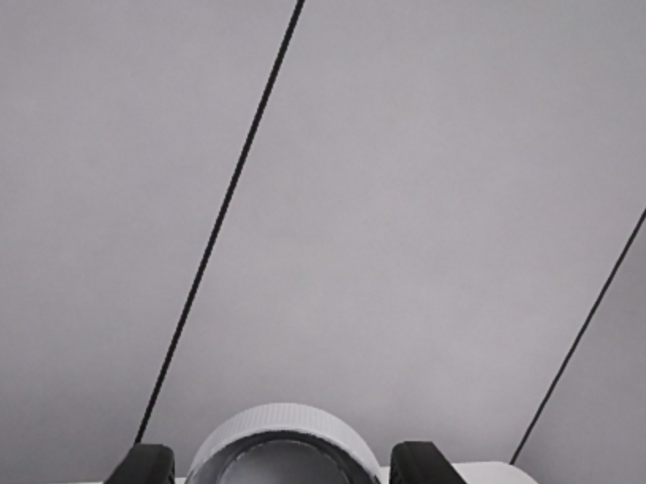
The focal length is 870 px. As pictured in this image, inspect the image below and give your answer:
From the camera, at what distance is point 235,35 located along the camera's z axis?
60.4cm

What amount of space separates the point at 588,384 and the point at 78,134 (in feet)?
1.796

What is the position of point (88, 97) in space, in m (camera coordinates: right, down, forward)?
(-0.154, -0.095, 0.560)

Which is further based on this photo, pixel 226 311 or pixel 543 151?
pixel 543 151

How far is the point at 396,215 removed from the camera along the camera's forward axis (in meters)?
0.729

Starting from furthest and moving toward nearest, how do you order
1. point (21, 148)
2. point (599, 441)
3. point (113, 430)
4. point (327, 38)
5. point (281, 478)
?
1. point (599, 441)
2. point (113, 430)
3. point (327, 38)
4. point (21, 148)
5. point (281, 478)

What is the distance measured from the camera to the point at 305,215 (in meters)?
0.697

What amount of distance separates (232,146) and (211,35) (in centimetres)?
8.9

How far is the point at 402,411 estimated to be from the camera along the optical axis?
0.823m

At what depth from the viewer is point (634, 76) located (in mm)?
761

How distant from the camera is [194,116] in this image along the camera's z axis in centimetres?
61.4

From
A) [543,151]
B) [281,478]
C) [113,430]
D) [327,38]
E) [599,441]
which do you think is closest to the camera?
[281,478]

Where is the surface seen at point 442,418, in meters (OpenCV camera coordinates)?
(0.114, 0.170, 0.845)

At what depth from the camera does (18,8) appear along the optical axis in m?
0.508

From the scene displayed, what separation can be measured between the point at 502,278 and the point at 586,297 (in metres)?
0.103

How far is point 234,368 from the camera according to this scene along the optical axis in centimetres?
73.2

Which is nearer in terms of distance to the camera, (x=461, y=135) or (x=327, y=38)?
(x=327, y=38)

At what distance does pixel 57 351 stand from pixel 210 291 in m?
0.129

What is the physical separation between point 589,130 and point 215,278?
349 mm

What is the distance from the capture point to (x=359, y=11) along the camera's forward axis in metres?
0.643

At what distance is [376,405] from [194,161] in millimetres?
311

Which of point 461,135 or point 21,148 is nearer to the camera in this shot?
point 21,148

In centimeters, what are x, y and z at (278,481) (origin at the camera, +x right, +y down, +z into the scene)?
(-0.7, 3.6, 13.0)
